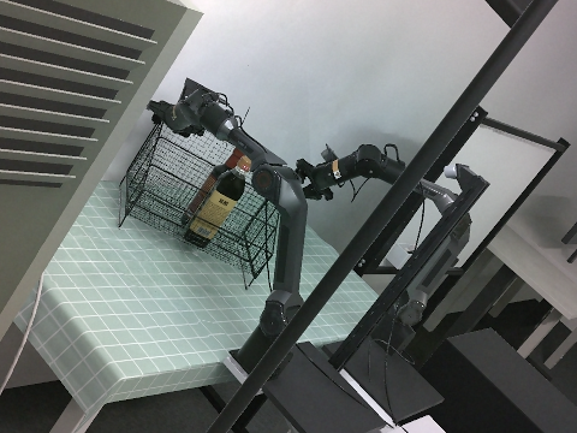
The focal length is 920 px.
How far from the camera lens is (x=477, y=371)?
2841 mm

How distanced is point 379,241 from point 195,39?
99.3cm

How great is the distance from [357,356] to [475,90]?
132.5 cm

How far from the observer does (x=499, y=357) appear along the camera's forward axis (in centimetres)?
304.3

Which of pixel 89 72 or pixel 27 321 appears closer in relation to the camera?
pixel 89 72

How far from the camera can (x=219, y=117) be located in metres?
1.91

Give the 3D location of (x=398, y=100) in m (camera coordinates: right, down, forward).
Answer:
(0.367, -0.387, 3.082)

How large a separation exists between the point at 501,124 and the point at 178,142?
3.386 feet

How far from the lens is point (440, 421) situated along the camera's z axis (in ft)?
9.52

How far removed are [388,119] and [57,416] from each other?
1439mm

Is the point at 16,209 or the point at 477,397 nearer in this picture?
the point at 16,209

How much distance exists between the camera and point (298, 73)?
2.55 metres

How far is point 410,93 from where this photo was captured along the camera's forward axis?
3107 mm

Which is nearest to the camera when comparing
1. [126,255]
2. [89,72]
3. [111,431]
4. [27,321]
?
[89,72]

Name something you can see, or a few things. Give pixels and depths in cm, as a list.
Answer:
- black wire rack (135,160): 225.9 cm
- dark seasoning bottle (226,201): 212.2 cm

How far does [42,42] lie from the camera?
1.20 meters

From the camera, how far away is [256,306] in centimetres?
219.7

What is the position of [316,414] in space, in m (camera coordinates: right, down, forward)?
(0.058, 0.405, 1.887)
